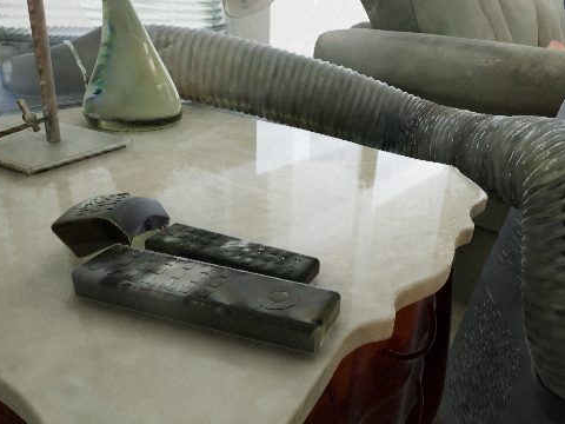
The Euclidean distance from the table lamp seen at (28,160) to the desk lamp seen at (145,94) measures 8.3 in.
Relative to the camera, the dark grey remote control seen at (172,291) sits at a depth of 12.4 in.
In the real world, the longest dimension of the dark grey remote control seen at (172,291) is about 7.1 in.
